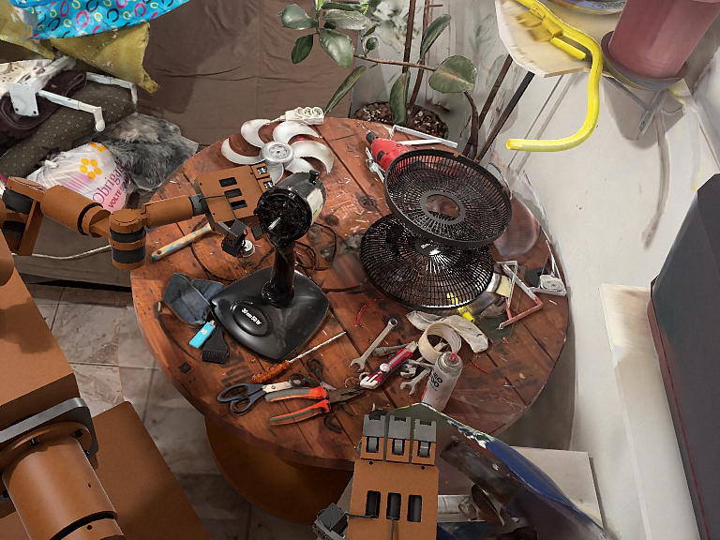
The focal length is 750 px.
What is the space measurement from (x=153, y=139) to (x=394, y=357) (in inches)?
50.01

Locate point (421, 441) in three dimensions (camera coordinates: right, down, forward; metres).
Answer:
(0.087, 0.244, 1.072)

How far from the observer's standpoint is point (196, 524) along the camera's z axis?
1807mm

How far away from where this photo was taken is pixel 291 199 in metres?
1.408

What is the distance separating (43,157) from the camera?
2193 millimetres

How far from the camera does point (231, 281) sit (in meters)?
1.717

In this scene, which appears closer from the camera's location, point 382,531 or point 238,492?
point 382,531

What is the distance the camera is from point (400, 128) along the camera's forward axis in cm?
214.4

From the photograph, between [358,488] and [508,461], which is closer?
[358,488]

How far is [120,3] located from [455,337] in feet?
4.486

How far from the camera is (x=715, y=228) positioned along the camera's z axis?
34.44 inches

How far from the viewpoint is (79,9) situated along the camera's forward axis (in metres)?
2.115

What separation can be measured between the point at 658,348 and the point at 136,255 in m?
0.976

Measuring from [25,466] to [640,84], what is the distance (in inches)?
45.88

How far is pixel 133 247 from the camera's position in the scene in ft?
4.804

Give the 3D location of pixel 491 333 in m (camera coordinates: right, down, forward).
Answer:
(0.304, 0.146, 1.736)

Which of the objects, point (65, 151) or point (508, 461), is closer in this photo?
point (508, 461)
